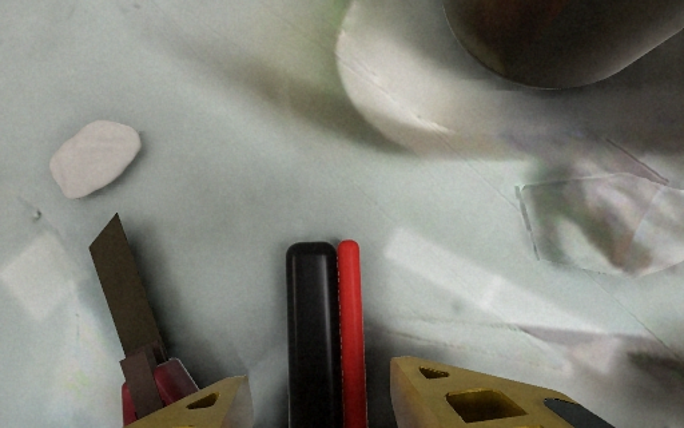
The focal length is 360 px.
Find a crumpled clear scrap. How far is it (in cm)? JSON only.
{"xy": [615, 237], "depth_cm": 9.4}
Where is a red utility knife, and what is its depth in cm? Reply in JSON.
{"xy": [151, 380], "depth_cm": 8.7}
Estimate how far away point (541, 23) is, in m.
0.081
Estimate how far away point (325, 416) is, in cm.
8.8
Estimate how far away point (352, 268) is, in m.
0.092
